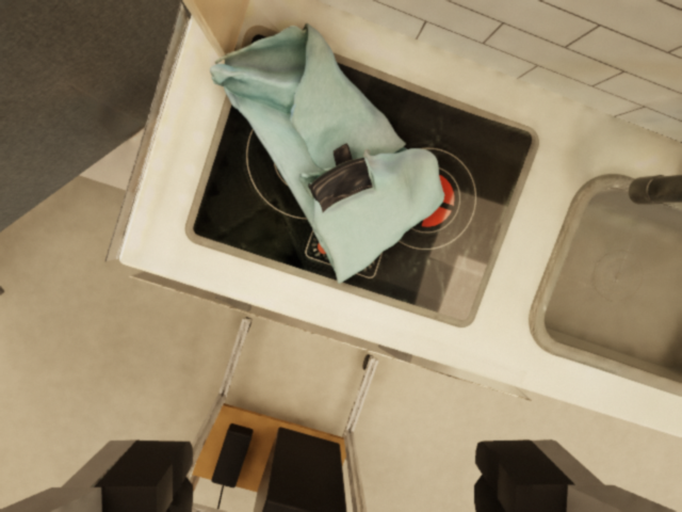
**How far apart are the light blue cloth seen at <286, 93> and the spot at pixel <99, 309> in real space, point to point?**
About 0.952 m.

**Is the distance from the camera to the spot at pixel <346, 12> smaller than the distance from the camera to the spot at pixel <171, 355>? Answer yes or no.**
Yes

**Give me the difference in range between the spot at pixel <99, 309> and the spot at pixel <497, 52>, the first being farther.**
Roughly 0.704 m.

**Distance of the light blue cloth seen at <286, 93> from the lens?**
It's about 0.328 m away.

**depth from camera for the spot at pixel <421, 152>**
Close to 0.337 m.

**Give me the direct distance from the spot at pixel <421, 152> to the spot at pixel <497, 52>.**
Around 0.105 m.

